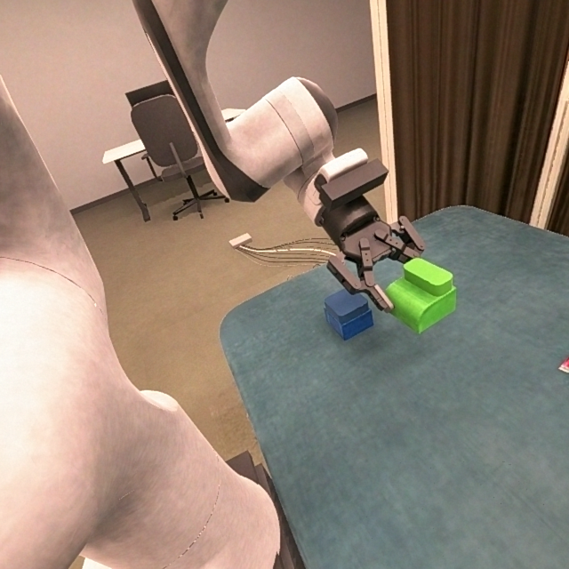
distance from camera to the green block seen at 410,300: 400 mm.
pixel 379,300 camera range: 426 mm.
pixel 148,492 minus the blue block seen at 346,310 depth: -350 mm.
